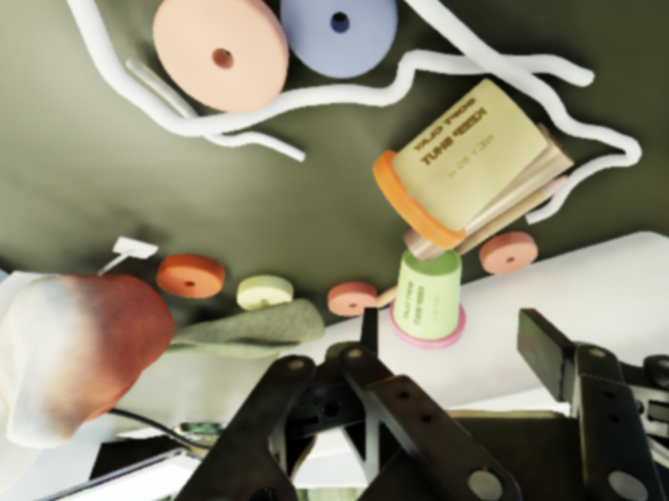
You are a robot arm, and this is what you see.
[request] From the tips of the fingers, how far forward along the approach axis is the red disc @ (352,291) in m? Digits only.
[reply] 0.076
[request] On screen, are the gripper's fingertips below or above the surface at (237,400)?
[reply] above
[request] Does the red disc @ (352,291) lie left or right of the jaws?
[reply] left
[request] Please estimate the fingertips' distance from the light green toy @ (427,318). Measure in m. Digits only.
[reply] 0.039
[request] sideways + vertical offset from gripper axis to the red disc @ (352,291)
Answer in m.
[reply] left: 0.051, down: 0.013
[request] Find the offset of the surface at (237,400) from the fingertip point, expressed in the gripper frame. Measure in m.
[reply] left: 0.220, down: 0.229, forward: 0.250
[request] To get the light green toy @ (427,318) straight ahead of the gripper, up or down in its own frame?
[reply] down
